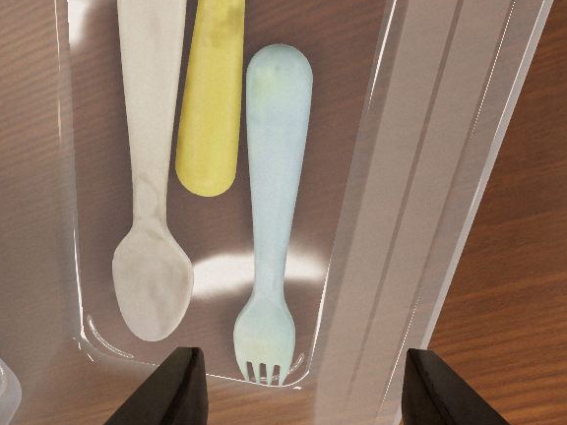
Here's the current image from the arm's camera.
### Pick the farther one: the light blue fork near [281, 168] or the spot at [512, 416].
spot at [512, 416]

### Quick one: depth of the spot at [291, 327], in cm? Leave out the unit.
23.7

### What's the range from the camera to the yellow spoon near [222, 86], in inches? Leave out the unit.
7.4

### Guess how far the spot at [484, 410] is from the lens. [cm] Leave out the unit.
7.3

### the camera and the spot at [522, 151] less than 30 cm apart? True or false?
true

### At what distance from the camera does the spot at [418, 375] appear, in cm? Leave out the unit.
8.4

